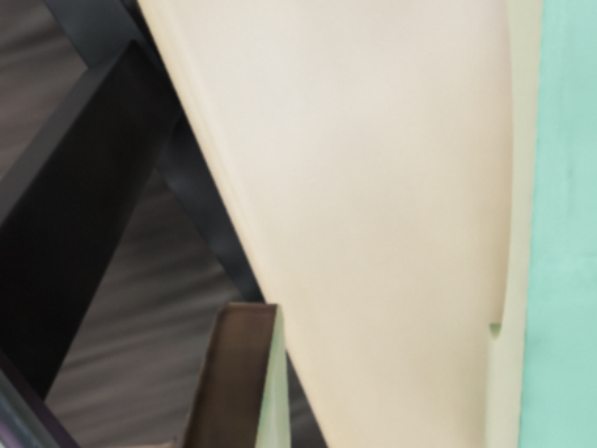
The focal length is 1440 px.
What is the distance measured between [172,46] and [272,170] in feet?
0.116

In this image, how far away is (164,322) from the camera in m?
1.496

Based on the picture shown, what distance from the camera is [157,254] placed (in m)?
1.467

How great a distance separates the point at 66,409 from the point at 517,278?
1.323 m

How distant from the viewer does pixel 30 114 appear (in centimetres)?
141.9

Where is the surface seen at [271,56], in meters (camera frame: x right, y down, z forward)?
(-0.006, -0.036, 0.312)

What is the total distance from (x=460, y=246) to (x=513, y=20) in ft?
0.214

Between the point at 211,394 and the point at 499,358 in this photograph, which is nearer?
the point at 211,394

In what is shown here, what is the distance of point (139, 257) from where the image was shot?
57.86 inches

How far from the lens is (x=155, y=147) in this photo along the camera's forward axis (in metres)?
1.138

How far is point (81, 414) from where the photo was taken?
154.3 centimetres

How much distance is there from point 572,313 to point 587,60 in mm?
45

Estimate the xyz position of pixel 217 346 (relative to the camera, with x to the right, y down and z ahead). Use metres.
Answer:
(-0.008, 0.012, 0.142)

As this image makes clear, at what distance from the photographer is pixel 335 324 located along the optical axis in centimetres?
33.3

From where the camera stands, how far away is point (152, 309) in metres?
1.491

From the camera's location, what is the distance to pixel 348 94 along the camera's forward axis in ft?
1.029

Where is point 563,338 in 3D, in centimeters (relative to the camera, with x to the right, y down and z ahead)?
(4.6, 2.0, 24.9)

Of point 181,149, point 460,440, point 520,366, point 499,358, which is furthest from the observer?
point 181,149

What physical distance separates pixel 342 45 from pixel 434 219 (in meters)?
0.045

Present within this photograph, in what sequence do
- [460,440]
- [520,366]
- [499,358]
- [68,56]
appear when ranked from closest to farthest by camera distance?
[520,366], [499,358], [460,440], [68,56]

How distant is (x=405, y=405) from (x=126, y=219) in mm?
675

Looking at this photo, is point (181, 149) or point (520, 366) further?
point (181, 149)
